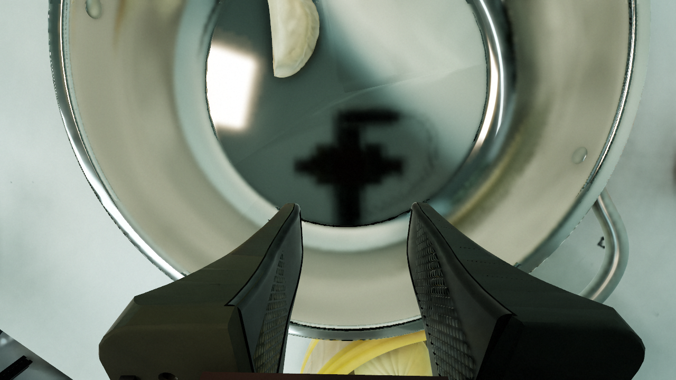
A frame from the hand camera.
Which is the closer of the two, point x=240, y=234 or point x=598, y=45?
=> Point x=598, y=45.
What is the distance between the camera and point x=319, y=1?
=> 20.6 centimetres.
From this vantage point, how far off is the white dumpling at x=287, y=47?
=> 19.1 centimetres.
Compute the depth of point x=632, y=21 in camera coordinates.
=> 14.0 centimetres.
